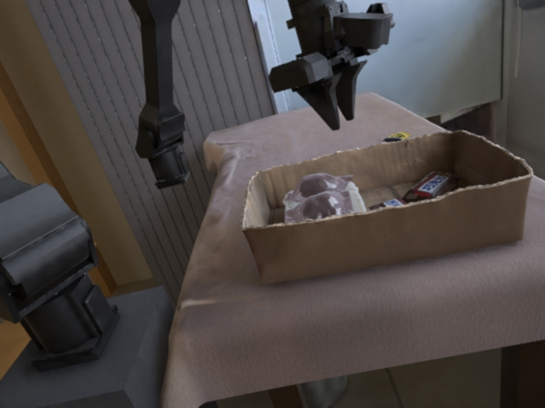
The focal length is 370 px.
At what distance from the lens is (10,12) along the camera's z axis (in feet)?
4.397

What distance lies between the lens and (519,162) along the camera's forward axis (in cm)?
33.4

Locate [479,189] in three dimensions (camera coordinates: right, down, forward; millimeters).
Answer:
(174, -12, 308)

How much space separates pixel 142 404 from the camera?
0.327 m

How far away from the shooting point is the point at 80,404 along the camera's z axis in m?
0.309

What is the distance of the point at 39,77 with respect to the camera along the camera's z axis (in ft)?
4.712

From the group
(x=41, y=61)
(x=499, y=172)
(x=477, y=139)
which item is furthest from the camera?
(x=41, y=61)

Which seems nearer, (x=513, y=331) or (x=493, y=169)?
(x=513, y=331)

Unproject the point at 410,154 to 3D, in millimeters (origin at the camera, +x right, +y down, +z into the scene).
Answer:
(179, -65, 476)

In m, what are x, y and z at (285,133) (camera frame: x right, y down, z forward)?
(0.032, -0.174, 0.896)

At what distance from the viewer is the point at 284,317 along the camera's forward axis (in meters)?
0.342

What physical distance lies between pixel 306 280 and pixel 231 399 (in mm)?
905

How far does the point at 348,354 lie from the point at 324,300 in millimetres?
56

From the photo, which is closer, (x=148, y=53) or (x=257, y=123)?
(x=148, y=53)

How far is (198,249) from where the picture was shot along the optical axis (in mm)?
477

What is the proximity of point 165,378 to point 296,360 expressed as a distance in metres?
0.127

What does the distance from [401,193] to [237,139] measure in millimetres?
575

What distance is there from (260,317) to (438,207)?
0.189 metres

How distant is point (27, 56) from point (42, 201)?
1445 millimetres

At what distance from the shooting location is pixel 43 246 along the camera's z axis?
295mm

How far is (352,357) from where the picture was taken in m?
0.345

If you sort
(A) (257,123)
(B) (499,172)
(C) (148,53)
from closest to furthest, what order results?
1. (B) (499,172)
2. (C) (148,53)
3. (A) (257,123)

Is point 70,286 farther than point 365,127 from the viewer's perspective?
No
